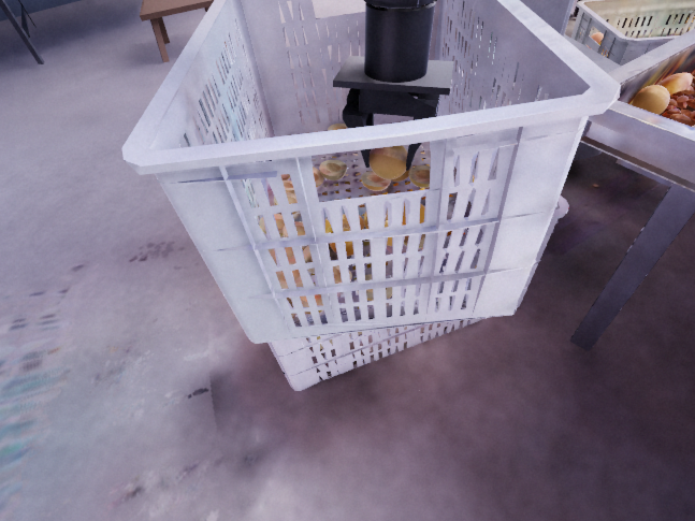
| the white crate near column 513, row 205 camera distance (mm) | 334 |
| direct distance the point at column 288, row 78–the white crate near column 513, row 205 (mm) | 533 |
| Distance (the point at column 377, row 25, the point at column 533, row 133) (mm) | 150 |
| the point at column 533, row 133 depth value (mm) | 284 |
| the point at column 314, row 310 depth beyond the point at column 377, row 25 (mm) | 127 |
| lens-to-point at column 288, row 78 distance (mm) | 705 |
